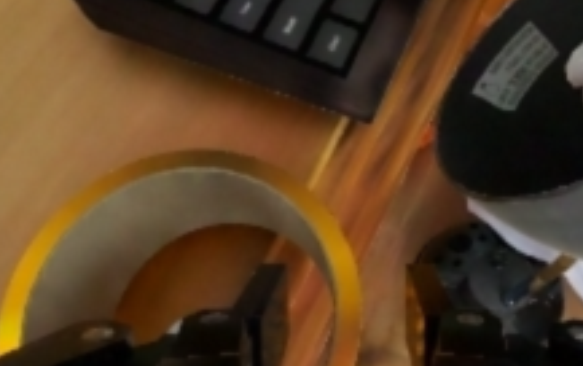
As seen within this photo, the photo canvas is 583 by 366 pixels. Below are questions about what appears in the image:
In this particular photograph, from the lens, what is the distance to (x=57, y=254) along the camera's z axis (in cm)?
14.3

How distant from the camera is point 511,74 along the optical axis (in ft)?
0.663

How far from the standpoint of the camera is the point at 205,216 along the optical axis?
0.181 meters

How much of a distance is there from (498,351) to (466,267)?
460mm

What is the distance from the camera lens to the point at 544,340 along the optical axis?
495 millimetres

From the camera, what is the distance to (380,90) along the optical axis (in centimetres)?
19.4

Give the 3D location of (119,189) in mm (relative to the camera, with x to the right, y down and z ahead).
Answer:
(-46, 2, 146)

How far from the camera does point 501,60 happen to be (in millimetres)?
201

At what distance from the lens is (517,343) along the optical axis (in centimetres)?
9.2

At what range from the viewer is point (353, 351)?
12.3cm

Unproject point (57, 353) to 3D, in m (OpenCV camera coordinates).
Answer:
(-0.036, 0.027, 0.086)
